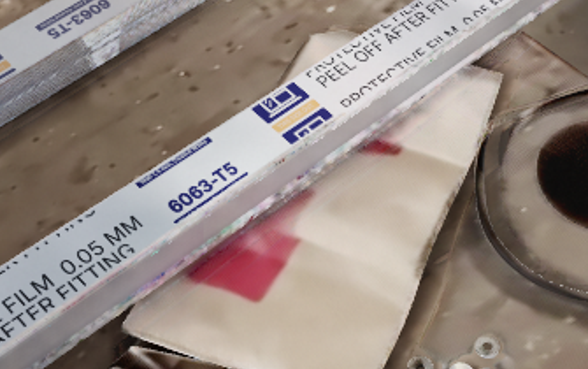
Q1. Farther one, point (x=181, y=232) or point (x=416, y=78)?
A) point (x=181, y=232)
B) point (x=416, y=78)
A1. B) point (x=416, y=78)

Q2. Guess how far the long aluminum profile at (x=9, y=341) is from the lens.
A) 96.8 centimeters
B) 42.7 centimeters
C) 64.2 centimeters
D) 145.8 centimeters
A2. C) 64.2 centimeters

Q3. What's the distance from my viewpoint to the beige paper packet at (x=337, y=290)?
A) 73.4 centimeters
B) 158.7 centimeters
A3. A) 73.4 centimeters

